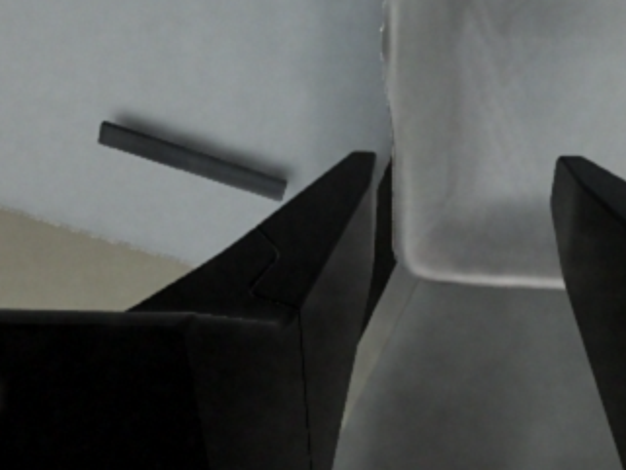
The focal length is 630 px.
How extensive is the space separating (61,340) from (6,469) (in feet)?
0.042

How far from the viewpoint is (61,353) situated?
0.040 meters

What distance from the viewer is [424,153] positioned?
0.149 m

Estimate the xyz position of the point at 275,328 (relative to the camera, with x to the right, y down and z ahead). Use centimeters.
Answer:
(-0.3, 0.8, 5.6)

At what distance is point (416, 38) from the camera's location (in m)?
0.132

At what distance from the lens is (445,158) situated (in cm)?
15.3

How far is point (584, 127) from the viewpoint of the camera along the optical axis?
0.146 metres

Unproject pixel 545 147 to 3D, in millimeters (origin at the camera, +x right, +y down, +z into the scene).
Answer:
(58, -22, 151)

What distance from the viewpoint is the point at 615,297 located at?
80mm

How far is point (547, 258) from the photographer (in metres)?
0.162

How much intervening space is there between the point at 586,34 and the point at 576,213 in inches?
2.47

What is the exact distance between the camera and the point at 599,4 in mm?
127

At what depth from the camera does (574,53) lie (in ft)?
0.443

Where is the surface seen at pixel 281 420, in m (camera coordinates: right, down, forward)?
(-0.002, 0.016, 0.061)
